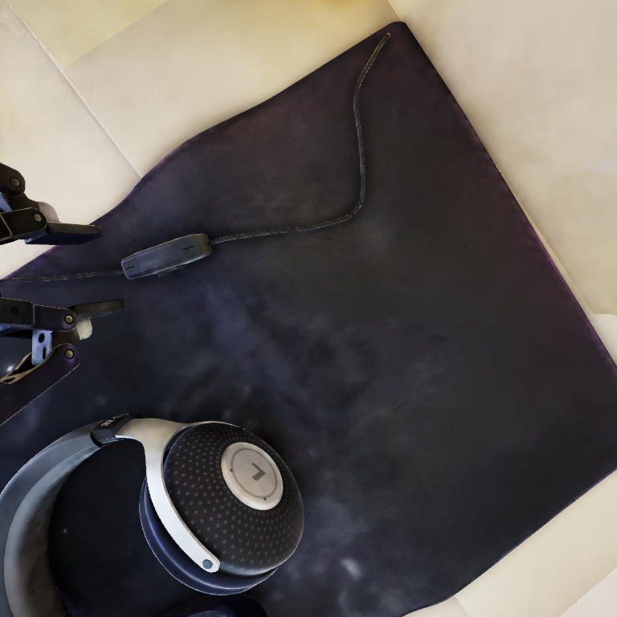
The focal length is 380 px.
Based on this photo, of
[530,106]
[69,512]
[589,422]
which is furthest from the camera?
[589,422]

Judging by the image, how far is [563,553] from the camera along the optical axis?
323mm

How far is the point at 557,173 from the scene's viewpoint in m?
0.261

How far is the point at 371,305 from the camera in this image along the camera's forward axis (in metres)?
0.293

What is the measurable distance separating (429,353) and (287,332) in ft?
0.373

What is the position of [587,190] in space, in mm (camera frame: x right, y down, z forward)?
(183, -77, 250)

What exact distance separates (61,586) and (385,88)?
45.9cm

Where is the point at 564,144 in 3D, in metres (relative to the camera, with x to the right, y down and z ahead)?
(0.163, -0.105, 0.243)

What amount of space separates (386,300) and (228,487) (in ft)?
0.559

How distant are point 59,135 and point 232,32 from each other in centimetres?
15.2

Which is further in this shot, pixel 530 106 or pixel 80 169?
pixel 80 169

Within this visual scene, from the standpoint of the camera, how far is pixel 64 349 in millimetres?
199

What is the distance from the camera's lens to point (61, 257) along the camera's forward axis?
28.9 cm

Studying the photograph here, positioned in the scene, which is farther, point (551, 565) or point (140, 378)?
point (551, 565)

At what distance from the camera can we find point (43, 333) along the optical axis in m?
0.203

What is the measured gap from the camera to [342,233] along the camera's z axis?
0.290m

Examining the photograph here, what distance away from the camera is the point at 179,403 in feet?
0.987

